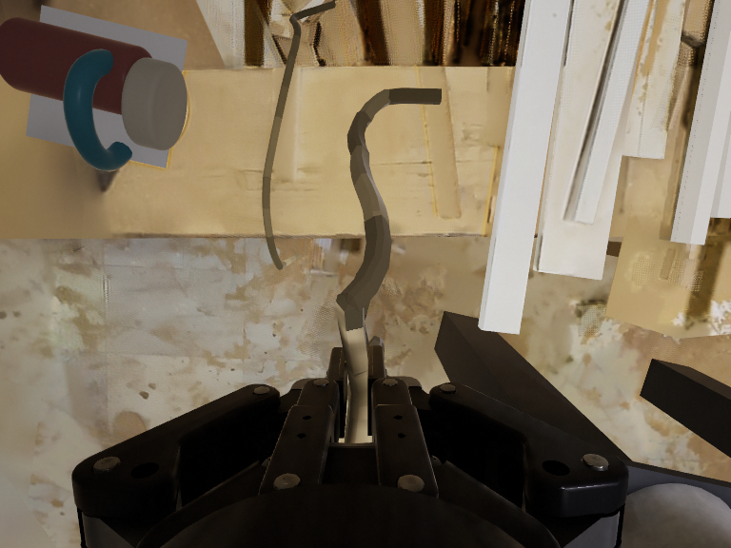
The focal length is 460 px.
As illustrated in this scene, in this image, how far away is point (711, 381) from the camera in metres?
1.178

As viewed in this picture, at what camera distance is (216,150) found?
60.0cm

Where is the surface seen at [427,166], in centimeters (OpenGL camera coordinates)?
(8.1, 14.0, -60.5)

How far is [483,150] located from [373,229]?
1.563ft

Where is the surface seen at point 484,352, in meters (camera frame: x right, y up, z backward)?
(0.239, -0.159, -0.936)

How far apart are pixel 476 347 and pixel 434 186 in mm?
463

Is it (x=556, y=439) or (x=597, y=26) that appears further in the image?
(x=597, y=26)

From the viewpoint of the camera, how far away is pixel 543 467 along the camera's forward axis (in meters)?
0.108

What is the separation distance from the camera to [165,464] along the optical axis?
0.108 metres

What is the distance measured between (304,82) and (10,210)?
421mm

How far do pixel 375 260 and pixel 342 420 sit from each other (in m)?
0.057

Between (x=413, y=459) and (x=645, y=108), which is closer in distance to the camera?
(x=413, y=459)

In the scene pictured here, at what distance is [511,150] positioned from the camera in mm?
585

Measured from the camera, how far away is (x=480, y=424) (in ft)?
0.430

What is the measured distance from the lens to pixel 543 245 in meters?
0.608

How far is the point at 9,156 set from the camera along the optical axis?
23.62 inches
